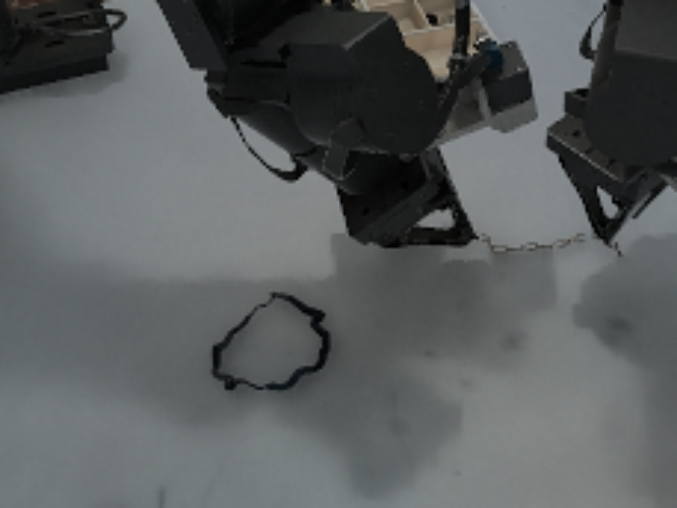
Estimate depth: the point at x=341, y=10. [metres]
roughly 0.651 m
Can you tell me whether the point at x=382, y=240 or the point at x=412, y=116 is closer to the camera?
the point at x=412, y=116
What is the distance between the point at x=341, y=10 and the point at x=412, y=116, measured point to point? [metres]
roughly 0.082 m
